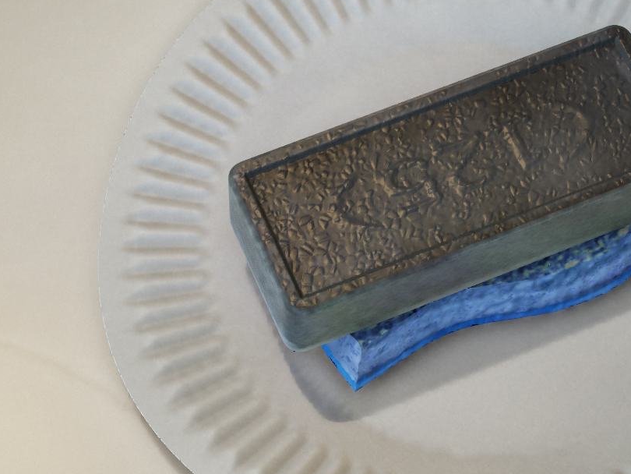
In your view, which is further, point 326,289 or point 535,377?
point 535,377

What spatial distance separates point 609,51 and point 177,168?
137 mm

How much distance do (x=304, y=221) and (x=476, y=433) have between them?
3.31 inches

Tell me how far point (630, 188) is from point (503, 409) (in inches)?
3.02

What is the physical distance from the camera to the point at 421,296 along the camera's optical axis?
558 millimetres

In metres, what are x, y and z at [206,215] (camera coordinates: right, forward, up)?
(-0.034, 0.599, 0.007)

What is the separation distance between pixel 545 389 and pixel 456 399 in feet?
0.088

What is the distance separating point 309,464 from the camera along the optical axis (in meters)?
0.557

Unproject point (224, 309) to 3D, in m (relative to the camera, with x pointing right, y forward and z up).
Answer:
(-0.027, 0.585, -0.022)

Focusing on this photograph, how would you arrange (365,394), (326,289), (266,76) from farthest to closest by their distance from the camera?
(266,76) > (365,394) > (326,289)

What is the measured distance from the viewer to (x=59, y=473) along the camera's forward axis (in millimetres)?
566

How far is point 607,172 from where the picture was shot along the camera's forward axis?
21.83 inches

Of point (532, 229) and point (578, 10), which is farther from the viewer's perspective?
point (578, 10)

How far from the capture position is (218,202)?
601 millimetres

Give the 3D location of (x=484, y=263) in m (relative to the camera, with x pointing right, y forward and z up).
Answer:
(0.048, 0.556, -0.008)

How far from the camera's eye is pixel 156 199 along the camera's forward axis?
60.1 centimetres

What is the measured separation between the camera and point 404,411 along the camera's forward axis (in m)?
0.575

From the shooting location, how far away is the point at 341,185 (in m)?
0.550

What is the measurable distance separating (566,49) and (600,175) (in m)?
0.041

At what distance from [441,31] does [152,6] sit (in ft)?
0.307

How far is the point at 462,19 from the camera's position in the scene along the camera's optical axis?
62.8cm

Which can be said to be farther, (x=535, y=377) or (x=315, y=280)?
(x=535, y=377)

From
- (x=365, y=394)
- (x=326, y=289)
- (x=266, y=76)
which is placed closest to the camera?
(x=326, y=289)
